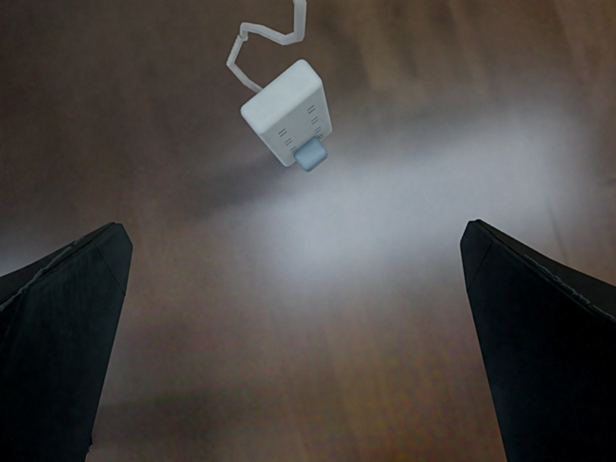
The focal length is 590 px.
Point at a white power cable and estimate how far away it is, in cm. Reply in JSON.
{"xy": [301, 5], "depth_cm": 30.8}
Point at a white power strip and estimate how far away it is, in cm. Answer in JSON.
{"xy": [284, 107], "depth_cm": 49.3}
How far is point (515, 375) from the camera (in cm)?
12.0
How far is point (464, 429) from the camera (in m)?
0.764
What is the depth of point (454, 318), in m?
0.777
